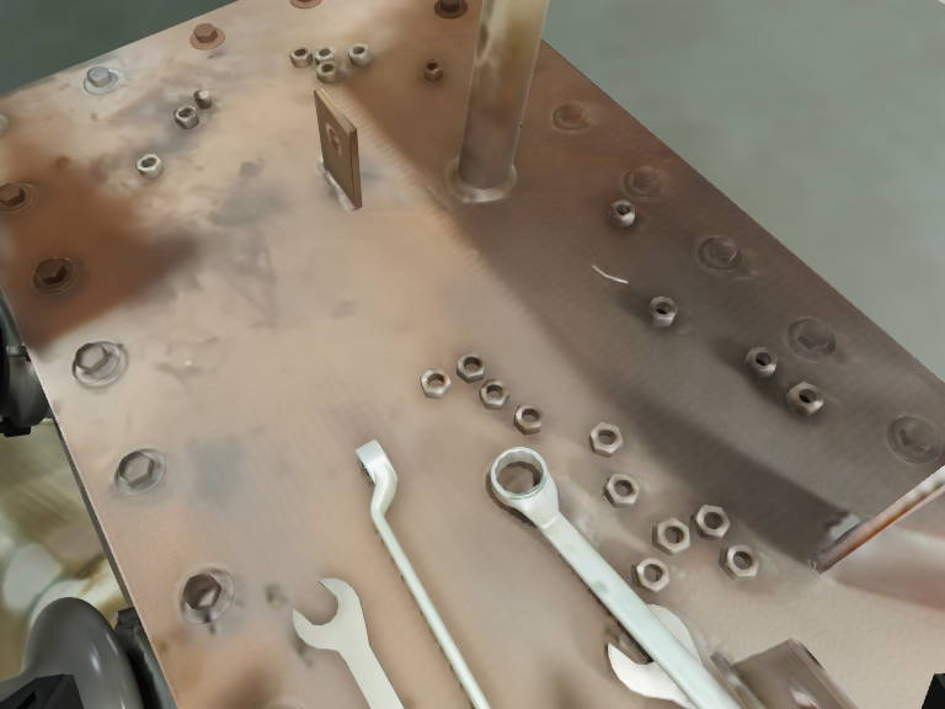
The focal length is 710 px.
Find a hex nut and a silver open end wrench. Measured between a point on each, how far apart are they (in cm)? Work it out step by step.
Hex nut: at (729, 556), depth ~ 31.3 cm
Silver open end wrench: at (370, 671), depth ~ 29.5 cm
Difference across the image ~ 16.0 cm
Depth difference = 31.3 - 29.5 = 1.8 cm
Distance = sqrt(difference across the image**2 + depth difference**2) = sqrt(16.0**2 + 1.8**2) = 16.1 cm
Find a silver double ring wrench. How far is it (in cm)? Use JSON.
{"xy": [651, 638], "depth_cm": 29.4}
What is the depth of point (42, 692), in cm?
8.7
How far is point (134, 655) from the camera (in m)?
0.353
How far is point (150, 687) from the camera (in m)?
0.343
